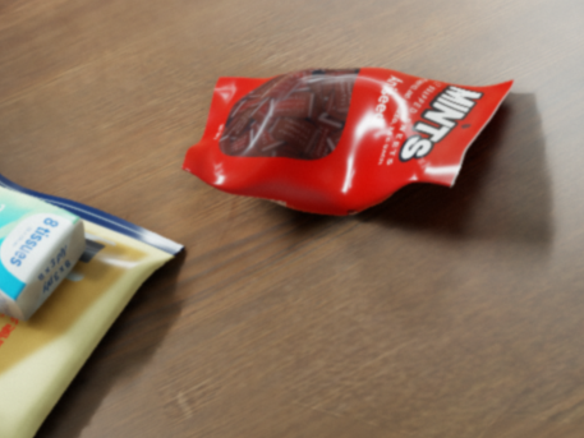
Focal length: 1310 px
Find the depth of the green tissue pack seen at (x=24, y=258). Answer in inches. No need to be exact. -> roughly 23 in
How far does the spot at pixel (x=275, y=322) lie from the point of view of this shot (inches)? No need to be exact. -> roughly 24 in
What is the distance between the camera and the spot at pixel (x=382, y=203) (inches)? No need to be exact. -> roughly 25 in
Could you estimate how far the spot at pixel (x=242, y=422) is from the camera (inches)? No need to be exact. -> roughly 23 in
